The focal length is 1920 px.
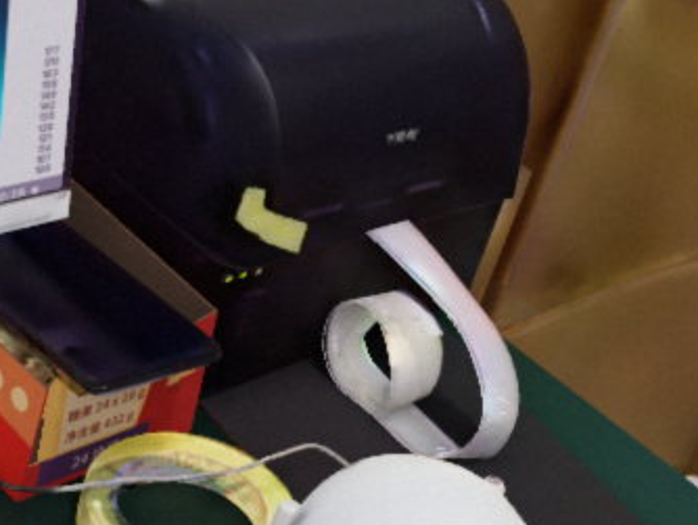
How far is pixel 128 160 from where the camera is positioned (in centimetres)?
103.2

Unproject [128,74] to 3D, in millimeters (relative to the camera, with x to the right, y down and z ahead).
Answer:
(-115, -98, 1015)

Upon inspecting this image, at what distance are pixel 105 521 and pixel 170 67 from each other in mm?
237

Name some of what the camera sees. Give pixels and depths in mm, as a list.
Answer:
- black phone [149,335]: 946 mm
- white label roll [400,331]: 1068 mm

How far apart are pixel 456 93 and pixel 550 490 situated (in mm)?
225

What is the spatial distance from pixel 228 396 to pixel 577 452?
8.12 inches

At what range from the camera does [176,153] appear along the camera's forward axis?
1003 millimetres

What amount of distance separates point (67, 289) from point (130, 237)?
0.205 feet

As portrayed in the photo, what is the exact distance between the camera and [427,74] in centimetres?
104.3

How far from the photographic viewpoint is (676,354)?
1593mm

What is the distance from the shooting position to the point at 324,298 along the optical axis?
1071mm

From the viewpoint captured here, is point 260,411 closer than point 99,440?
No

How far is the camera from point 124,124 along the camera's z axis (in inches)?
40.44

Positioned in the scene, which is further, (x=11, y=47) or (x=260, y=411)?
(x=260, y=411)

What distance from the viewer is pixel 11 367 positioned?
91.7 cm

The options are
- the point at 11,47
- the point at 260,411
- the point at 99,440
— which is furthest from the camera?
the point at 260,411

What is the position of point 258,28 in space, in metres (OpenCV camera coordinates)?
(-0.046, -0.118, 0.985)

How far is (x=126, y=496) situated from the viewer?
964 mm
